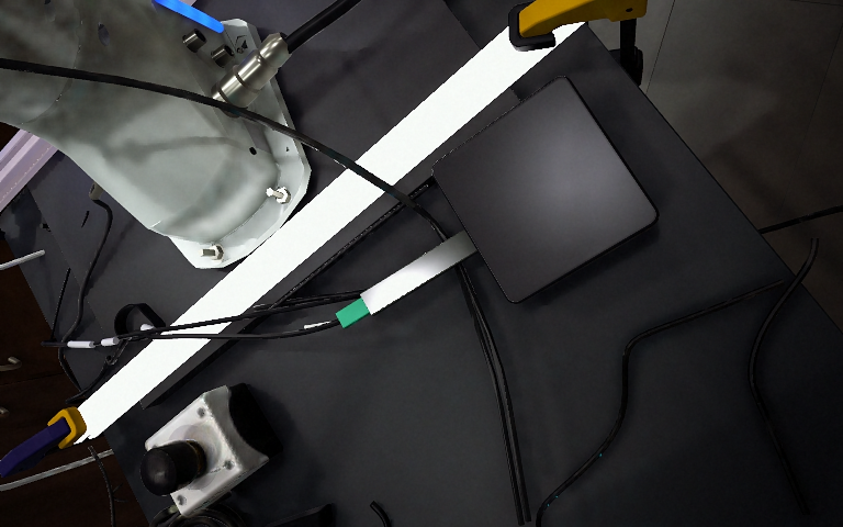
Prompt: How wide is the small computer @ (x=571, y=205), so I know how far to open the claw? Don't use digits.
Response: One hundred eleven millimetres

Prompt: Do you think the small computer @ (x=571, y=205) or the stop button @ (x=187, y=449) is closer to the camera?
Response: The small computer

